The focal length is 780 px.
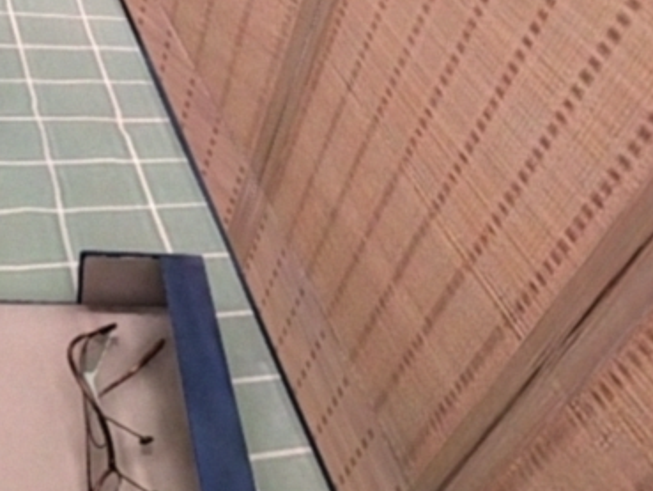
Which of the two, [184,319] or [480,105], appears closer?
[184,319]

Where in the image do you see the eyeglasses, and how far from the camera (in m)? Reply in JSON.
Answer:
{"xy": [80, 357], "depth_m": 0.285}

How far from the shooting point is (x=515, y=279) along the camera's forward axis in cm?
61.3

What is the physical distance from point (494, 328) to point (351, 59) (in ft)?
1.095

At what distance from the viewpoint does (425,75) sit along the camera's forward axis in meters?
0.713

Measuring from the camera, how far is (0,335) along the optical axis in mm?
301

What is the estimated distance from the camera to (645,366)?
52.0cm

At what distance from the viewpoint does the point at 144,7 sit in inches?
42.91

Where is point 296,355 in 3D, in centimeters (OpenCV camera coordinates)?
(-3.6, 13.1, 92.6)

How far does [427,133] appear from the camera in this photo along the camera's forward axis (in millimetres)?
710

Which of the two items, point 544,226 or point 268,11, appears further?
point 268,11

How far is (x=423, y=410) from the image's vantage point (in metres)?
0.709

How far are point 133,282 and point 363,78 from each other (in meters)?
0.520

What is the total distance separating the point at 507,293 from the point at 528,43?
18.2cm

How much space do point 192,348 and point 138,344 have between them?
0.043 meters

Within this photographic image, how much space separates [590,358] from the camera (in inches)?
21.54

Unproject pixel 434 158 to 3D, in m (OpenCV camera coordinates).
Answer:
(0.090, -0.072, 0.701)
